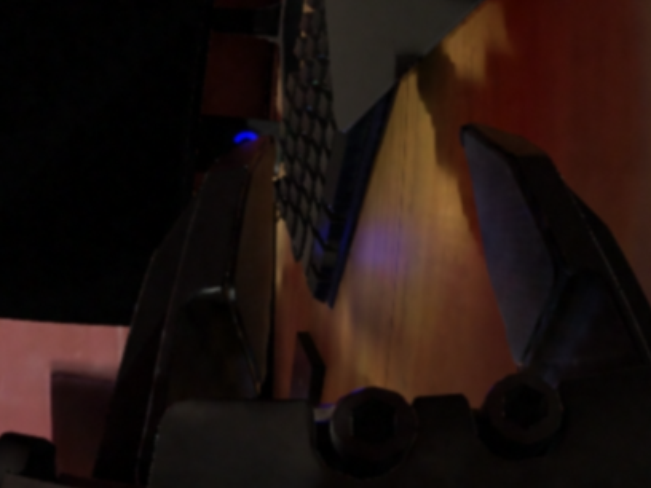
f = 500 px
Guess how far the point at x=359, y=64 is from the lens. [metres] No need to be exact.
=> 0.23
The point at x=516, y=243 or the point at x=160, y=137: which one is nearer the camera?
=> point at x=516, y=243
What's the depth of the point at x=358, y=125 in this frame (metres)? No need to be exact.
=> 0.26
